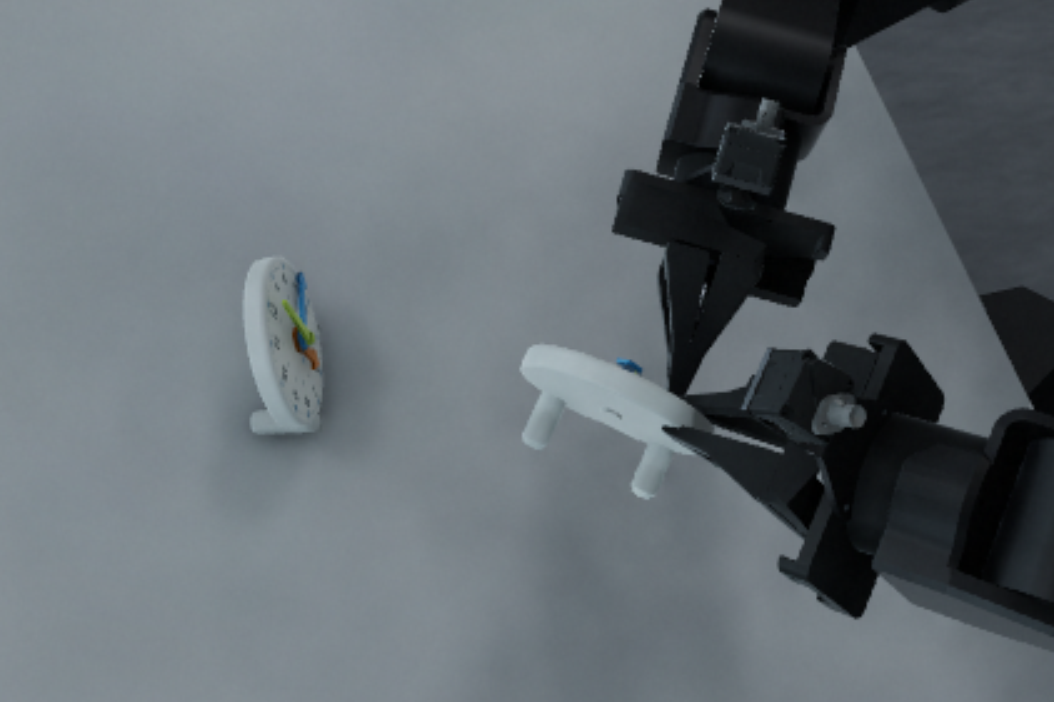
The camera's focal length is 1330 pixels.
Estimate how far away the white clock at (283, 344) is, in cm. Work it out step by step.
Physical size ≈ 9.3 cm
Opposite edges: (278, 257), (288, 431)
Size in the image = sqrt((288 - 278)^2 + (431 - 257)^2) = 174 px
Depth = focal length * physical size / size in the image = 1330 * 9.3 / 174 = 71.1 cm
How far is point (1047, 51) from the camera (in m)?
2.089
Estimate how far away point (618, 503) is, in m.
0.751
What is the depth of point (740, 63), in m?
0.634
